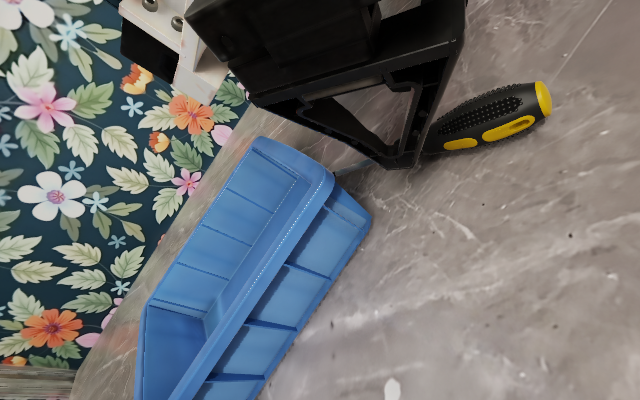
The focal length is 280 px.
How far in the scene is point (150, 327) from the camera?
0.764 ft

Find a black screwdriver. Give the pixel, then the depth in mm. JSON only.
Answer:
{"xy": [500, 116], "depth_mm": 136}

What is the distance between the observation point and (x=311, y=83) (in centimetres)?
8.2

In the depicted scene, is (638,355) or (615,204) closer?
(638,355)

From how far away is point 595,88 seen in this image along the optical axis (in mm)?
134

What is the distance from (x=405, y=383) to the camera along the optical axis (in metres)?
0.133

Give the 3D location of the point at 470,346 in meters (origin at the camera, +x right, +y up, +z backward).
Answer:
(0.066, -0.064, -0.122)

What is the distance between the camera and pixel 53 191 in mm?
481

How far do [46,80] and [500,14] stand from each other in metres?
0.610

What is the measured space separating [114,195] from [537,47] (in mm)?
635

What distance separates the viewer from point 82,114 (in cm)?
47.0

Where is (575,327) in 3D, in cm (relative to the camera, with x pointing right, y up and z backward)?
(9.4, -4.7, -10.2)

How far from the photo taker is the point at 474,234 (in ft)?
0.466

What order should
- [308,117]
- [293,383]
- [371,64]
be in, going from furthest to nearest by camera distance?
[293,383] > [308,117] > [371,64]

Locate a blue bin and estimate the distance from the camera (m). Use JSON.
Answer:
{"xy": [257, 231], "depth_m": 0.280}

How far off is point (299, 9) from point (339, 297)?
0.163m

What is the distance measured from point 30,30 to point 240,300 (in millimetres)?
557

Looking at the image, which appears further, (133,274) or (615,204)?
(133,274)

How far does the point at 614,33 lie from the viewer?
0.139m
